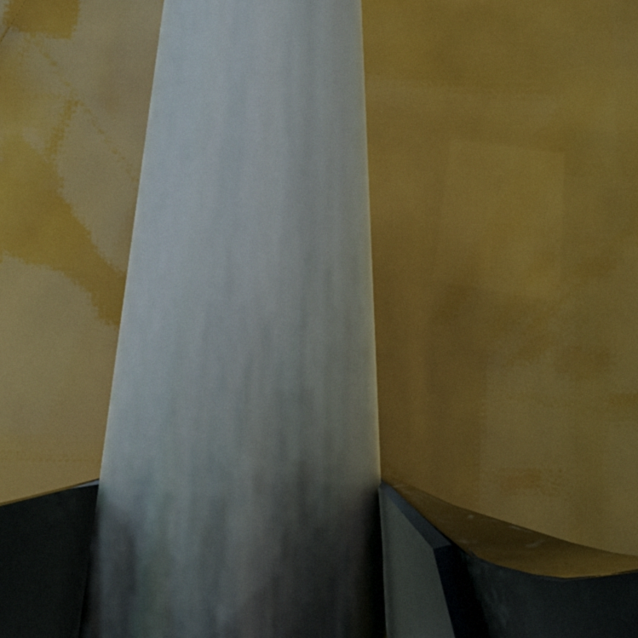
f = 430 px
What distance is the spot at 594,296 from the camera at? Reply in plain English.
Estimated at 21.1 centimetres.
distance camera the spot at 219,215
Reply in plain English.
About 8.6 centimetres.
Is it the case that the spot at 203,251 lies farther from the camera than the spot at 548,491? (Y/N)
N
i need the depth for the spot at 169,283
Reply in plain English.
It's about 8.4 centimetres away.
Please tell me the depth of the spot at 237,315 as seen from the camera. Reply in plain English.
8.0 centimetres from the camera.
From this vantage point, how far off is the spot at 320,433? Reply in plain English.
Maybe 7.8 centimetres.
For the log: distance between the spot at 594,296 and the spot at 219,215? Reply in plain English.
Straight line: 20.0 centimetres.
